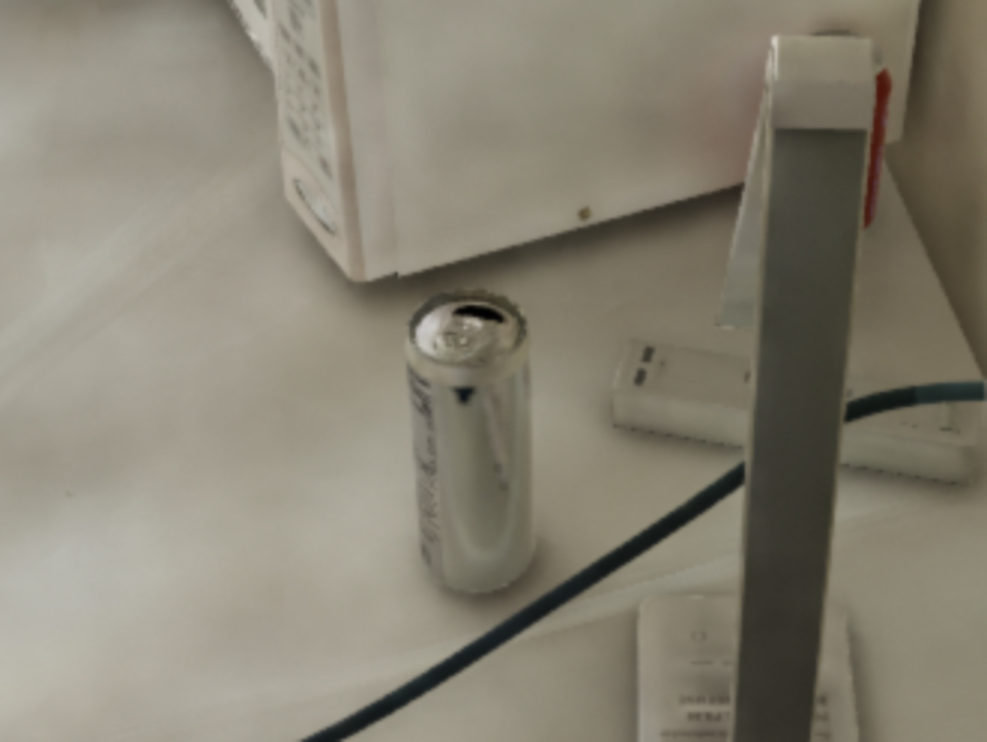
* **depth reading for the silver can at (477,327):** 84.8 cm
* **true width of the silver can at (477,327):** 5.5 cm
